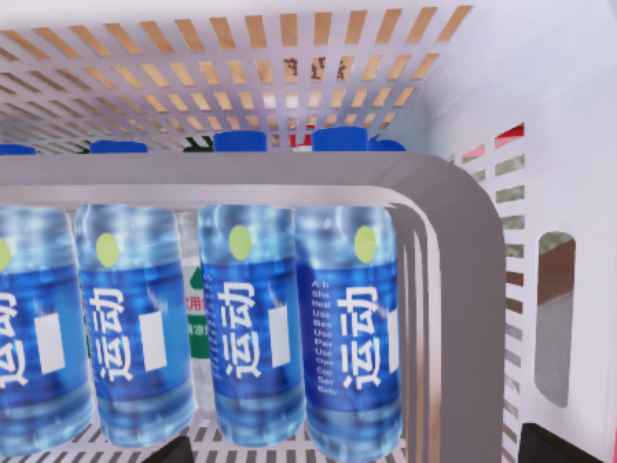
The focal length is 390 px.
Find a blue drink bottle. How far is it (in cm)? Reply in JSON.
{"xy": [357, 304], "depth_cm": 23.4}
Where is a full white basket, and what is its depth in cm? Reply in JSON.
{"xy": [564, 43], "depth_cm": 15.0}
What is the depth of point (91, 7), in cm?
14.8
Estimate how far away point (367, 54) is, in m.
0.183
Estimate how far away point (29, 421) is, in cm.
26.7
